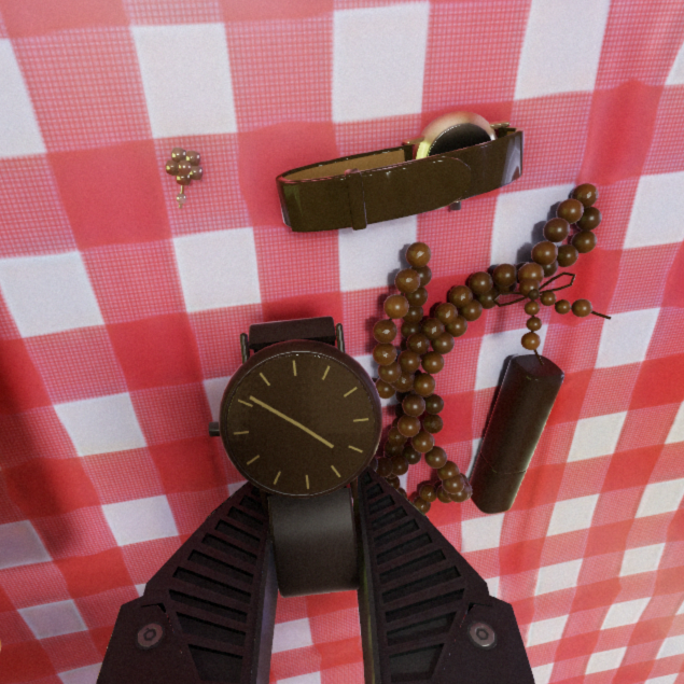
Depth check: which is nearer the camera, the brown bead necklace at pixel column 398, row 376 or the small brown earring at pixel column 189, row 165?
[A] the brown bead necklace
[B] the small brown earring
[B] the small brown earring
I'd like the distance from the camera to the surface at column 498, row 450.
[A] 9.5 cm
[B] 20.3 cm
[B] 20.3 cm
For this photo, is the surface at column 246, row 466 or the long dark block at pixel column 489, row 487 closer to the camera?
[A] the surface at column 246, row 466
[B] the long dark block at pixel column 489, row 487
[A] the surface at column 246, row 466
